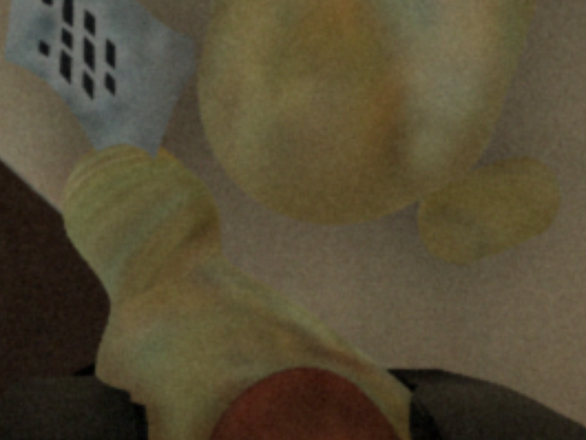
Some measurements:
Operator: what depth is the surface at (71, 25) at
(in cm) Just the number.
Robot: 13.4
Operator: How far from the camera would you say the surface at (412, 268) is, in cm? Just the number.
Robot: 18.0
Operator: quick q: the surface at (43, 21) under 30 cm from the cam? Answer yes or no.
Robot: yes
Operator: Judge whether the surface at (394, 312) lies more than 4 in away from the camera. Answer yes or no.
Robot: yes
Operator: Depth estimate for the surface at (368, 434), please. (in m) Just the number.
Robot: 0.125
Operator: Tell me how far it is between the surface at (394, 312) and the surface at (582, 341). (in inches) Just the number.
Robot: 0.9
